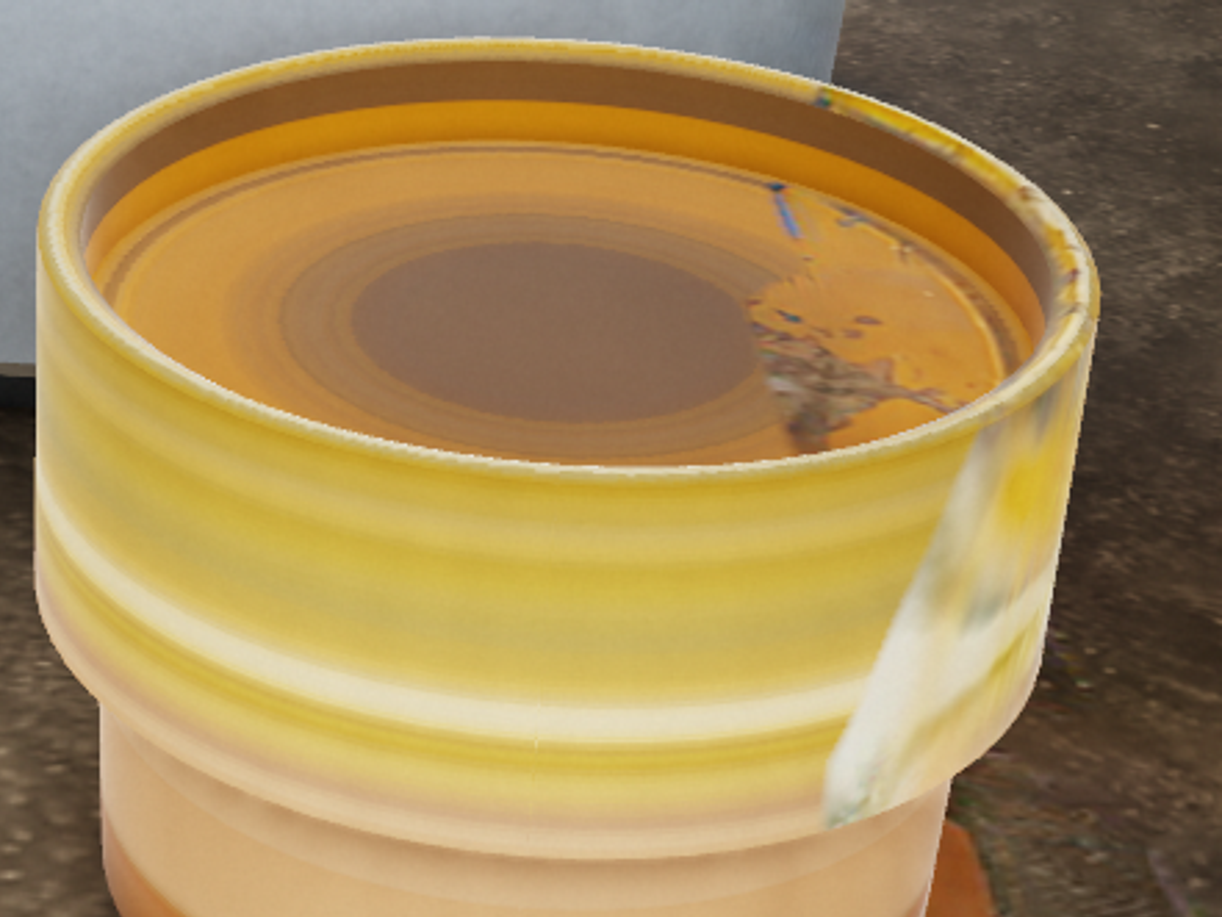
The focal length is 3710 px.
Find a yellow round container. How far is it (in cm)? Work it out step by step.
Position in the image: (356, 394)
Edge pixels: (36, 570), (1055, 570)
Span in pixels = 1055 − 36 = 1019 px
Physical span ≈ 27.1 cm
Distance from the camera = focal length × physical span / span in pixels = 3710 × 27.1 / 1019 = 98.7 cm
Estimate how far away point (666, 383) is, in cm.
100.3
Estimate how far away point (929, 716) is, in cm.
96.3
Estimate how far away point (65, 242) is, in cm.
100.3
